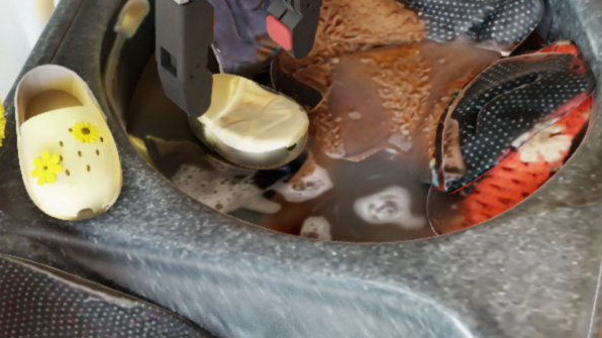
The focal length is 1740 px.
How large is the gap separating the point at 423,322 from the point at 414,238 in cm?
16.5

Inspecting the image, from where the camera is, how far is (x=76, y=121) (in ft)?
4.982

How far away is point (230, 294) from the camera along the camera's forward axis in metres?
1.488

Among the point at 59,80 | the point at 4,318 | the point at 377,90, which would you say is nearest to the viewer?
the point at 4,318

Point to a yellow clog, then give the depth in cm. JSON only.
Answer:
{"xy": [62, 115], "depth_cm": 152.1}

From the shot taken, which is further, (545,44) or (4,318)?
(545,44)

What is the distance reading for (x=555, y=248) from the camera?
1499 millimetres

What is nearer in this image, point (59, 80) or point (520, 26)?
point (59, 80)

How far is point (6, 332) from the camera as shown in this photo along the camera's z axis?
1.428 meters

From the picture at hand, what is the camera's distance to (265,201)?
1.634m

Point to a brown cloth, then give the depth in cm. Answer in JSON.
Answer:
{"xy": [403, 58], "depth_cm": 176.3}

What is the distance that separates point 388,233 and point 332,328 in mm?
159

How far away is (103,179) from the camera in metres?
1.499

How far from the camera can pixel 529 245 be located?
1500 millimetres

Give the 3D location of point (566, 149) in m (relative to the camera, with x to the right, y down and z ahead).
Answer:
(0.249, -0.018, 1.638)

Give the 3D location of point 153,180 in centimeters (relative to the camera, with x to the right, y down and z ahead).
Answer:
(-13.1, 1.0, 154.6)

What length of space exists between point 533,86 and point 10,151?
19.74 inches

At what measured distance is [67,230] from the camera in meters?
1.503

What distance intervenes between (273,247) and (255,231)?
2.4cm
